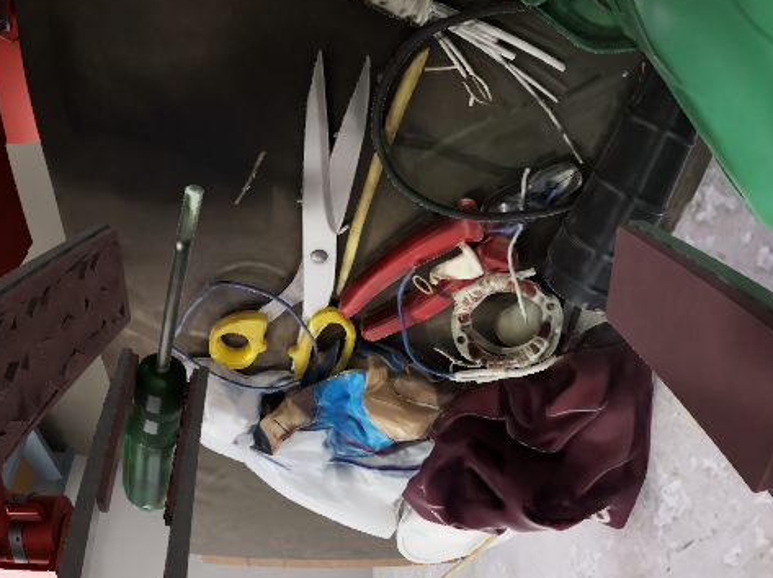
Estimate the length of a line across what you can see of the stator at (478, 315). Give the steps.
Actual span: about 9.1 cm
Endpoints: (457, 256), (501, 378)
Span in pixels = sqrt((501 - 457)^2 + (378 - 256)^2) = 130 px
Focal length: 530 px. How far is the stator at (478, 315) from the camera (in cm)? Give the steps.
Distance = focal length * actual span / span in pixels = 530 * 9.1 / 130 = 37.1 cm
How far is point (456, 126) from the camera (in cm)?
31.8
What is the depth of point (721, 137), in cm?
15.9
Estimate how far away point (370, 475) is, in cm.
42.6
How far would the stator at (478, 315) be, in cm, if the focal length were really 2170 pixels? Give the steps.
Distance = focal length * actual span / span in pixels = 2170 * 9.1 / 130 = 151.9 cm
